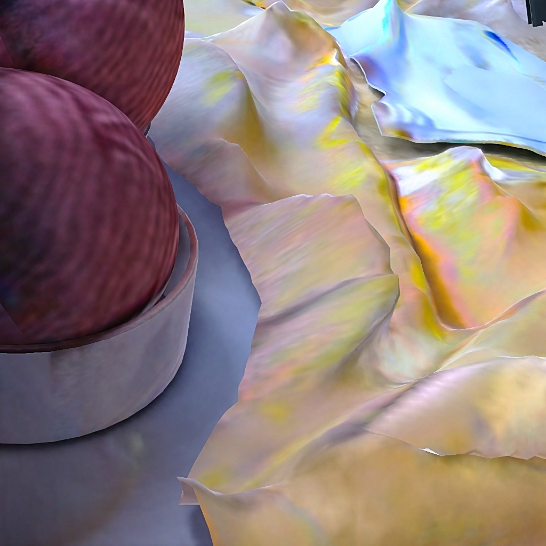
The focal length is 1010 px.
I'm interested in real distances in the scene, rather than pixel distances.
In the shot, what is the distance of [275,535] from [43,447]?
68 millimetres

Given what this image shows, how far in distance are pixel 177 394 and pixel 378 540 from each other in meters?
0.073

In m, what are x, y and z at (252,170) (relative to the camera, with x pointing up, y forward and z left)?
(0.032, 0.314, 0.006)

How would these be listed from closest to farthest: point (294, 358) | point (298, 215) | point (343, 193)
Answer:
point (294, 358)
point (298, 215)
point (343, 193)

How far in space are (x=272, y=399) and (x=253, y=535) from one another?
0.045m

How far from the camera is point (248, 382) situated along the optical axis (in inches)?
9.29

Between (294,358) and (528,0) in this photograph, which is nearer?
(294,358)

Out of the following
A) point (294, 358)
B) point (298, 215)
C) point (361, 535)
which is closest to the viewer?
point (361, 535)

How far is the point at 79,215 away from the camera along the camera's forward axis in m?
0.213

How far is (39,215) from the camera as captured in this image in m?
0.210

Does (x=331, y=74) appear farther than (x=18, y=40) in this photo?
Yes

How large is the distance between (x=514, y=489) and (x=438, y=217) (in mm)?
131

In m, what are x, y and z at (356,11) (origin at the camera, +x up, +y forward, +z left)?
(0.120, 0.465, -0.038)

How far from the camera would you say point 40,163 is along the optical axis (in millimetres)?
213

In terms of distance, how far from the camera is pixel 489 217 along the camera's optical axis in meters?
0.313

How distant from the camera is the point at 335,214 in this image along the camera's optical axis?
0.270 metres

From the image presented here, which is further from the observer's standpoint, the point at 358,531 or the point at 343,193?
the point at 343,193

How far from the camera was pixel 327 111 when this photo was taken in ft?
1.189

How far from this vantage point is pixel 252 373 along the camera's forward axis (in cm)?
23.7

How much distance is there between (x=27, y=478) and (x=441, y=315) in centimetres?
12.5

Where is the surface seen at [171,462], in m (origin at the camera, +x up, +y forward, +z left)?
(-0.044, 0.236, 0.024)

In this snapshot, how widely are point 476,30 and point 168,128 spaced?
0.184 metres

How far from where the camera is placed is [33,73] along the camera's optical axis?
0.780 ft
